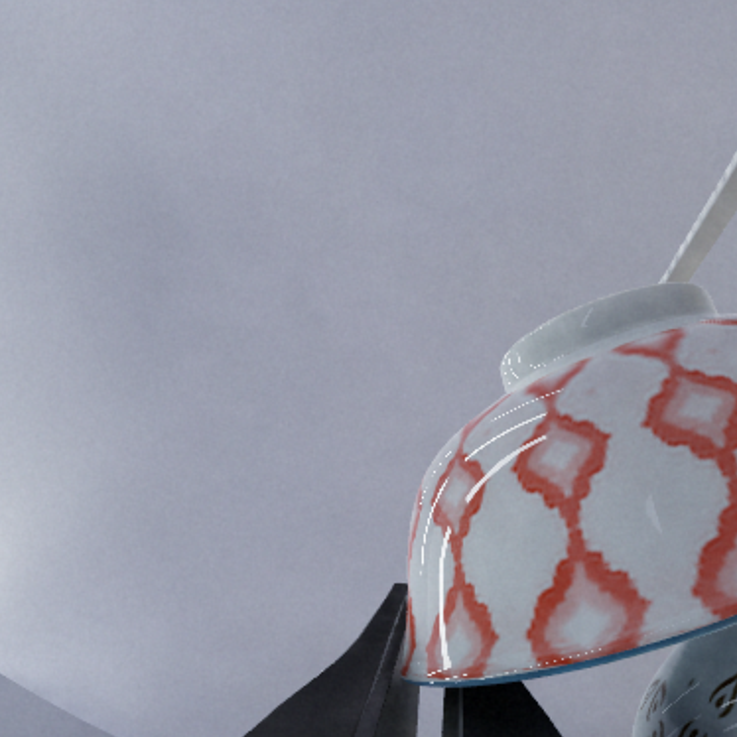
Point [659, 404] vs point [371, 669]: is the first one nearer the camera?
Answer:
yep
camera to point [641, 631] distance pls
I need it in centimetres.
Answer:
The depth is 7.4cm.
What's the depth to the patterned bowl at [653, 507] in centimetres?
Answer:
About 8.1cm from the camera.
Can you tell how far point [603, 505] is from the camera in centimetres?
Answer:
Maybe 8.5cm.
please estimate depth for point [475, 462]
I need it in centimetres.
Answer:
It's 10.5cm away.
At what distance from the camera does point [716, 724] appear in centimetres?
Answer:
Close to 9.3cm.
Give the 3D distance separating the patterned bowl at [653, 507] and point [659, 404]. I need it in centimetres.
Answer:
Just about 1.5cm.
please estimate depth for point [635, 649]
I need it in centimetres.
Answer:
About 7.3cm from the camera.
